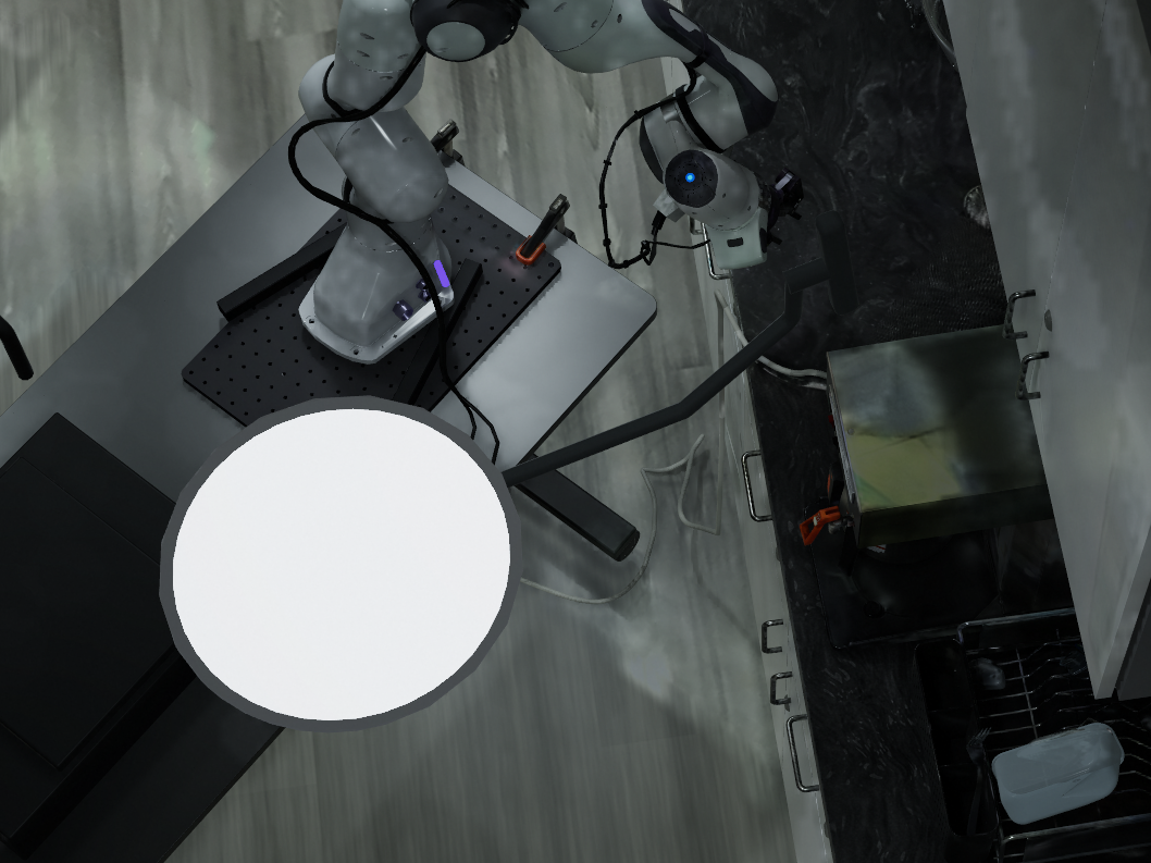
* **width of the cloudy tub in scene:** 0.3 ft
* **longest side of the cloudy tub:** 0.5 ft
* **nearest to cam (the cloudy tub|the cable at (696, 443)):** The cloudy tub
* **est. distance the cable at (696, 443) to the cloudy tub at (1077, 759):** 4.6 ft
